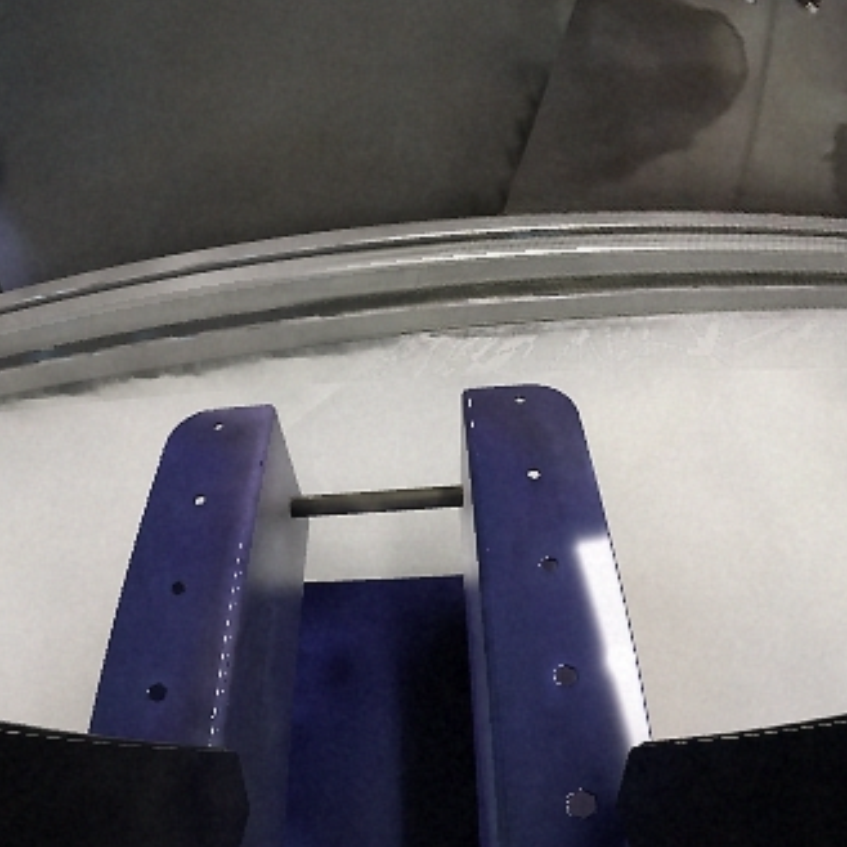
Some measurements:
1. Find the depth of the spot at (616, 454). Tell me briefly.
About 23.6 cm from the camera.
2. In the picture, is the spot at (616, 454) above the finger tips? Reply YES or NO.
YES.
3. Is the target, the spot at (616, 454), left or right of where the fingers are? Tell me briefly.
Right, no doubt.
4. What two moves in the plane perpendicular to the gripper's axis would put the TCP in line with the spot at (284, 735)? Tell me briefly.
It's 3.2 cm to the left and 3.5 cm down.
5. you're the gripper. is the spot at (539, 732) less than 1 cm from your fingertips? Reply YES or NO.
NO
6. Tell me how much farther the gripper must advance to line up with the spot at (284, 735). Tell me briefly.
Something like 4.9 cm.
